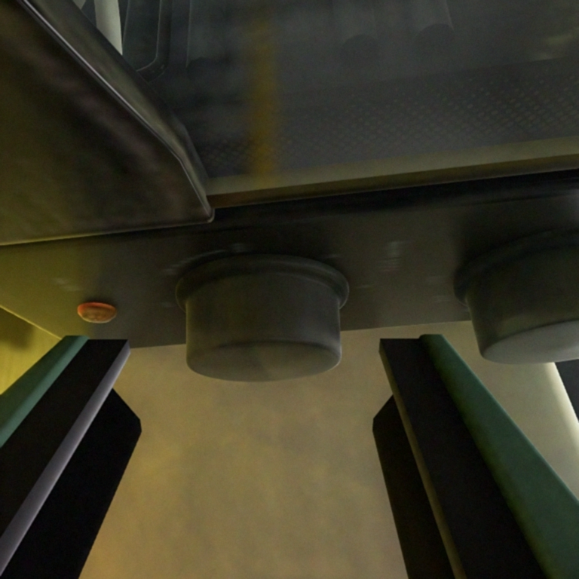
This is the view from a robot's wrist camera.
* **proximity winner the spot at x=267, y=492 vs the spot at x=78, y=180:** the spot at x=78, y=180
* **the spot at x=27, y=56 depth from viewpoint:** 4.8 cm
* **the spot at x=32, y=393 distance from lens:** 7.1 cm
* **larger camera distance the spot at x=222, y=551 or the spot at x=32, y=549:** the spot at x=222, y=551
